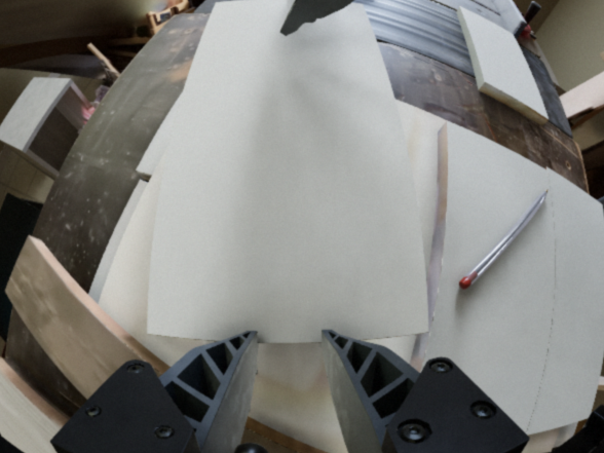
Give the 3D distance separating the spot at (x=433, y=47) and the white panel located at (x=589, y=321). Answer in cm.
Around 38.7 cm.
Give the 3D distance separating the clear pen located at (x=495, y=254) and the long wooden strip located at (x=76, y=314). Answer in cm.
Around 28.4 cm.
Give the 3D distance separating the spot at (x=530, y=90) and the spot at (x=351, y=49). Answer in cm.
Around 34.4 cm.
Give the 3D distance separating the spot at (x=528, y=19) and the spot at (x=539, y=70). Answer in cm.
Around 18.6 cm.
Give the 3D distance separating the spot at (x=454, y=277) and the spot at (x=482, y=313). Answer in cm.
Around 3.4 cm.
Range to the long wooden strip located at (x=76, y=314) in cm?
Around 13.4 cm.
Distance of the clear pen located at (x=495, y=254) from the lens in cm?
Around 15.2 cm.
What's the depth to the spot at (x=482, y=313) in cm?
Around 14.8 cm.
